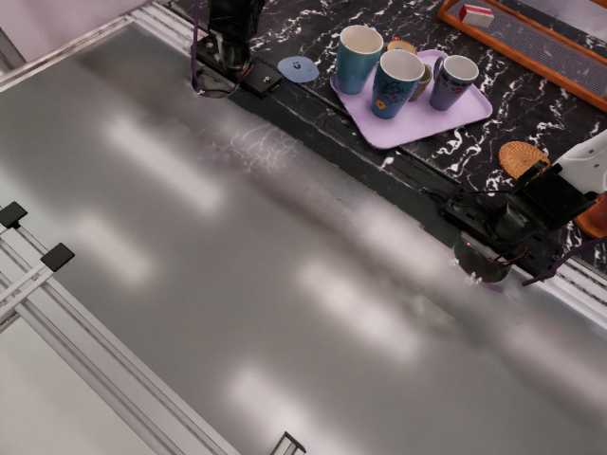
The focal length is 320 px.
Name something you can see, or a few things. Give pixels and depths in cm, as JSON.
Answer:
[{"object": "blue smiley coaster", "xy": [309, 73], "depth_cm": 69.2}, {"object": "grey blue cup", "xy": [460, 68], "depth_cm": 64.0}, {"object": "light blue cup", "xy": [367, 45], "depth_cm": 63.4}]

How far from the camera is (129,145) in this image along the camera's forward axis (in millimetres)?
571

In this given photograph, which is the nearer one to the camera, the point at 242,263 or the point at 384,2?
the point at 242,263

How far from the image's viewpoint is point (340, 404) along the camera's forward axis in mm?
423

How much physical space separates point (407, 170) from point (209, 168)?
0.369 meters

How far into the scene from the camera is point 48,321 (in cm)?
44.5

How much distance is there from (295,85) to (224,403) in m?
0.601

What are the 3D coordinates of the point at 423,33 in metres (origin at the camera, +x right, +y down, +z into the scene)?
(0.300, -0.486, 0.798)

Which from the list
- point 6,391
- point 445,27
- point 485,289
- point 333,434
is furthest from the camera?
point 6,391

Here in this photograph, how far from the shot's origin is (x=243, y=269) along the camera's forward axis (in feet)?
1.610

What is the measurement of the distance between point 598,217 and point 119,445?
1.365 metres

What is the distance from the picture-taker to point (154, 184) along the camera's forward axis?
0.541 m

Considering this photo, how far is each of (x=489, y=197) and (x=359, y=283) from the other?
0.312 meters

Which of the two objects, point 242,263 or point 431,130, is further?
point 431,130

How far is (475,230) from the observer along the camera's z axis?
1.772 feet

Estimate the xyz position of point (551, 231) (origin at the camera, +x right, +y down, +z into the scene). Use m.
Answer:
(0.358, 0.006, 0.460)

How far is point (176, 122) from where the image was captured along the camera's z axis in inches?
23.74

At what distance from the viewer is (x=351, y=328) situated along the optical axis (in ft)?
1.533
